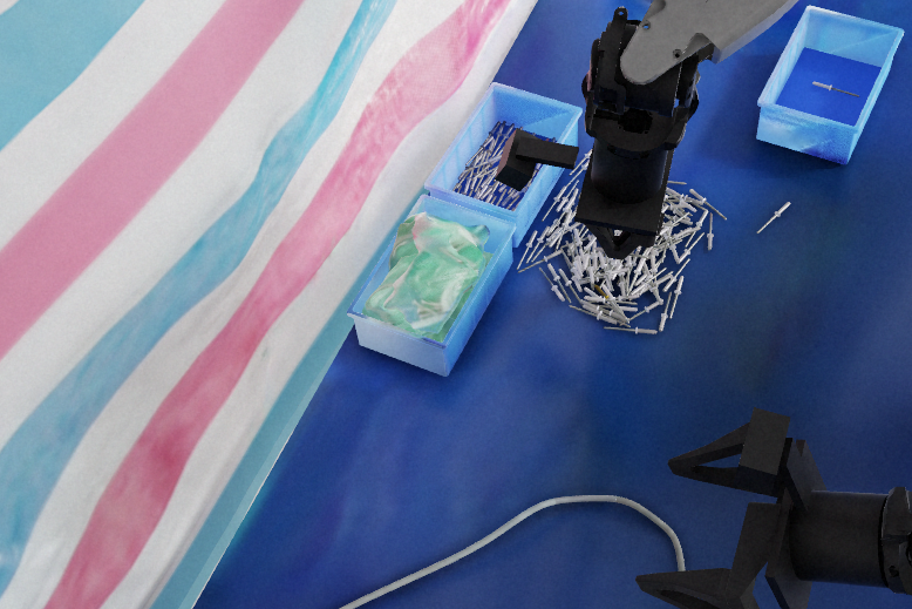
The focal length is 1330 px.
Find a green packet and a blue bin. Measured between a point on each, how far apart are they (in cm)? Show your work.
Green packet: at (472, 262), depth ≈ 115.6 cm
Blue bin: at (866, 44), depth ≈ 130.1 cm
Gap in the image plane ≈ 45.0 cm
Depth gap = 130.1 − 115.6 = 14.5 cm
Total distance = √(gap in the image plane² + depth gap²) = √(45.0² + 14.5²) = 47.3 cm
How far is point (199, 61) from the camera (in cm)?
91.2
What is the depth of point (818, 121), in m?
1.215
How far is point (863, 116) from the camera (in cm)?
121.0
